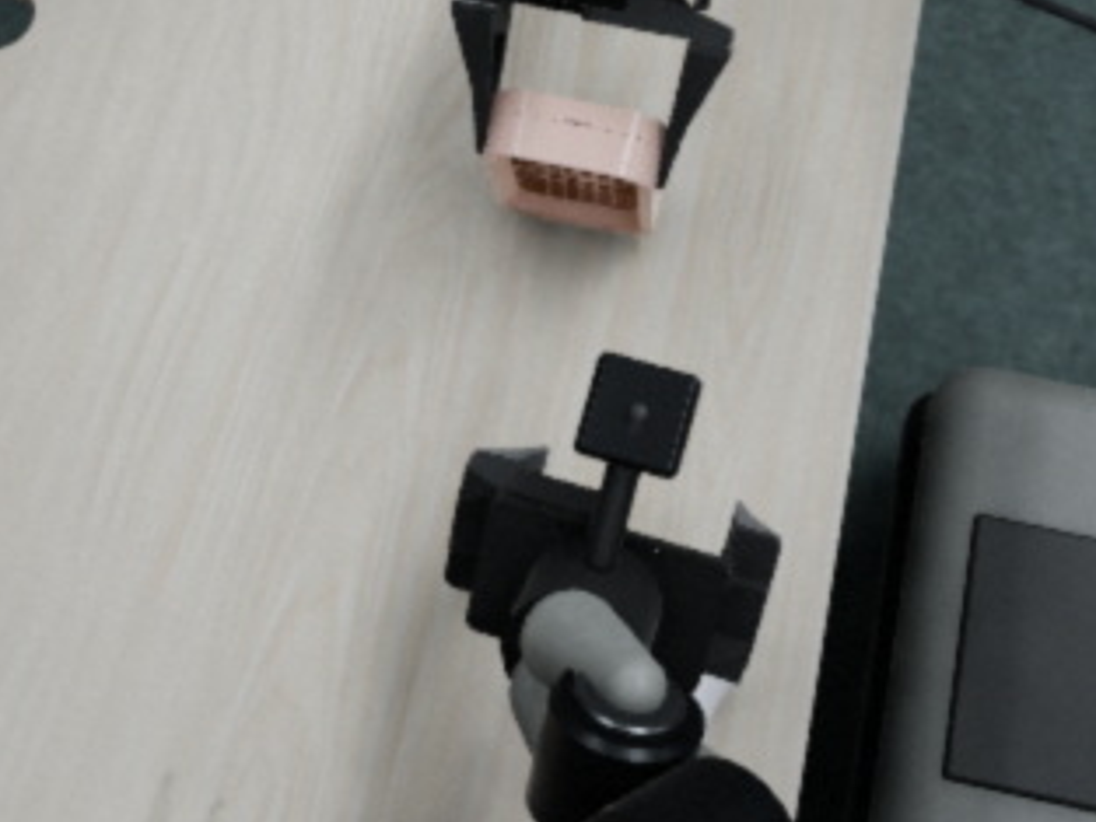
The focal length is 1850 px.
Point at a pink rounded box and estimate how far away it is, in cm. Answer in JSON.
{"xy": [551, 180], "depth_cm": 97.8}
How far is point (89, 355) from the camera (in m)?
0.945
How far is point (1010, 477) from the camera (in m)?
1.391
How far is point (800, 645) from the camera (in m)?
0.895
